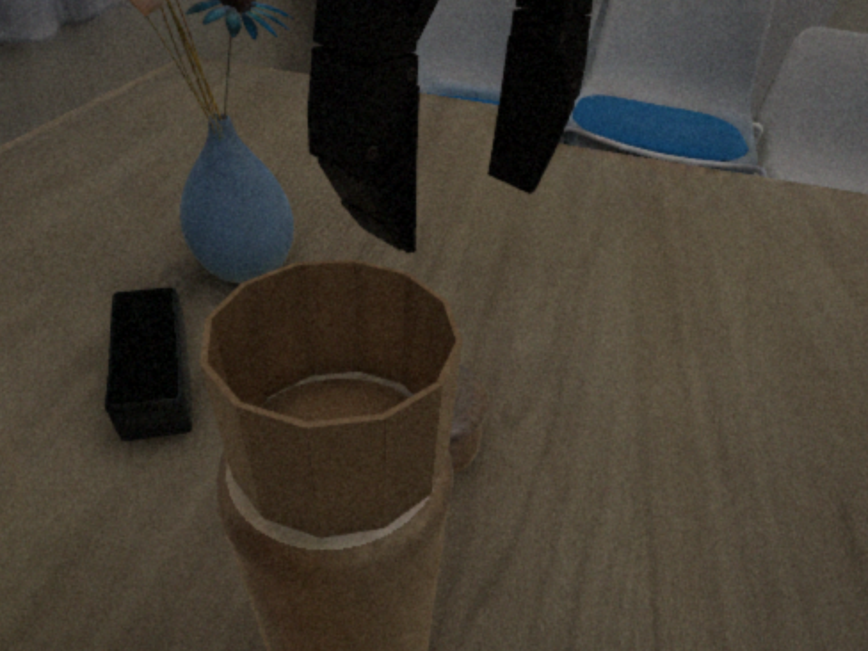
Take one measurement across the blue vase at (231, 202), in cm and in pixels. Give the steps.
Physical size ~ 8.2 cm
Opposite edges: (185, 238), (271, 172)
Size in the image = sqrt((271 - 185)**2 + (238 - 172)**2) = 108 px
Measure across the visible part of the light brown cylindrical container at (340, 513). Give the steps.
Physical size ~ 5.8 cm
Opposite edges: (215, 500), (446, 514)
Size in the image = sqrt((446 - 215)**2 + (514 - 500)**2) = 231 px
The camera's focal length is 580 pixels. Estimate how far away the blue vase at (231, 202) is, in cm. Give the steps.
Depth = focal length * physical size / size in the image = 580 * 8.2 / 108 = 44.0 cm
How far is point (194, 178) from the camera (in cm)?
42.2
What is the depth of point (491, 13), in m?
1.578
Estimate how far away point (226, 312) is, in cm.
13.6
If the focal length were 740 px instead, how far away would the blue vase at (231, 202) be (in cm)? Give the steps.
Depth = focal length * physical size / size in the image = 740 * 8.2 / 108 = 56.2 cm
